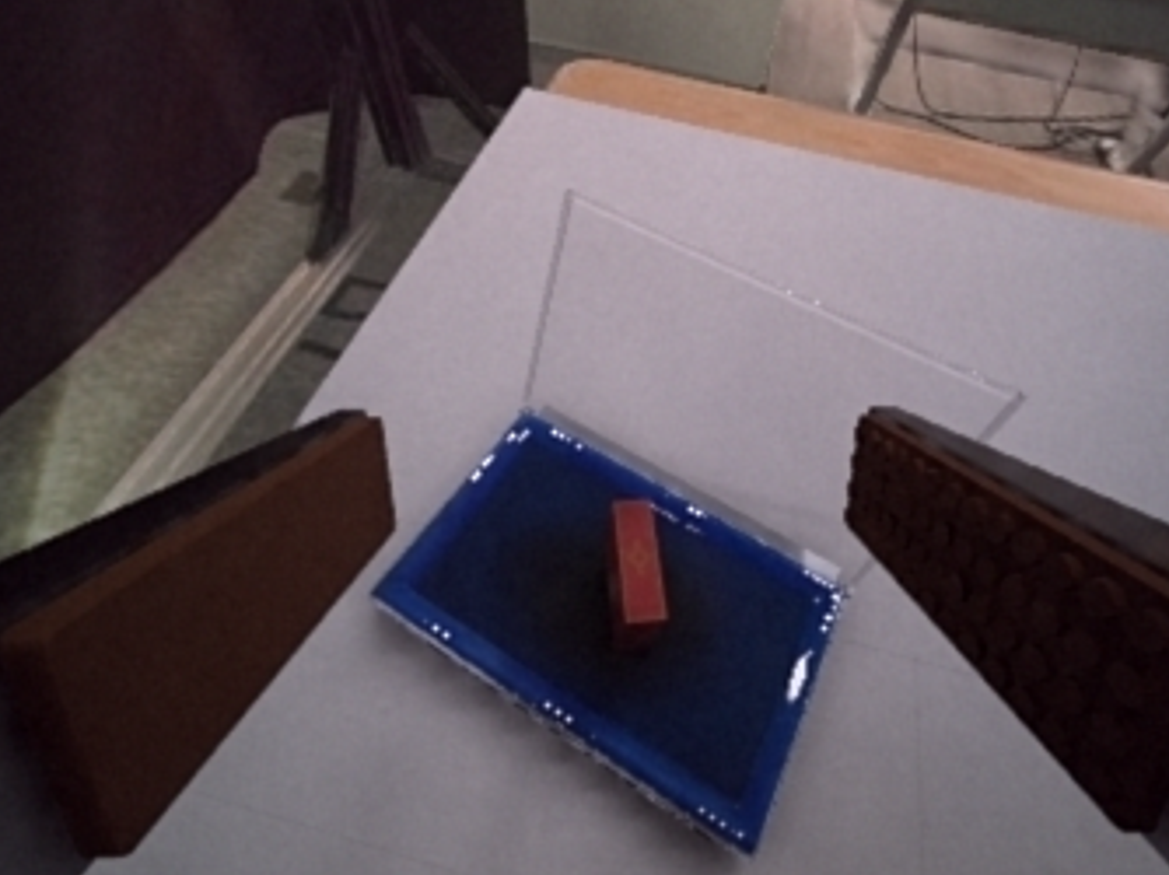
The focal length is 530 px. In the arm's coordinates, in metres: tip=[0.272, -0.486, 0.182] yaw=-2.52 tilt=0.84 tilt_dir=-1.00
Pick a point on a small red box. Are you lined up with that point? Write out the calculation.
Small red box: pixel (628, 551)
Where the gripper would land if it went straight down: (599, 577)
Offset right in the image ≈ 0.006 m
Offset up in the image ≈ -0.004 m
Image right, in the arm's axes = (cos(yaw), sin(yaw)) = (cos(-2.52), sin(-2.52)) = (-0.813, -0.582)
Image up, in the arm's axes = (-sin(yaw), cos(yaw)) = (0.582, -0.813)
Move = offset right × image right + offset up × image up = 0.006 × (-0.813, -0.582) + (-0.004) × (0.582, -0.813) = (-0.007, 0.000) m
Goal = tip + move = (0.272, -0.486) + (-0.007, 0.000) = (0.265, -0.486) m
Length of the move = √((-0.007)² + 0.000²) = 0.007 m
Lined up (within 0.02 m)? 0.007 < 0.02, so yes
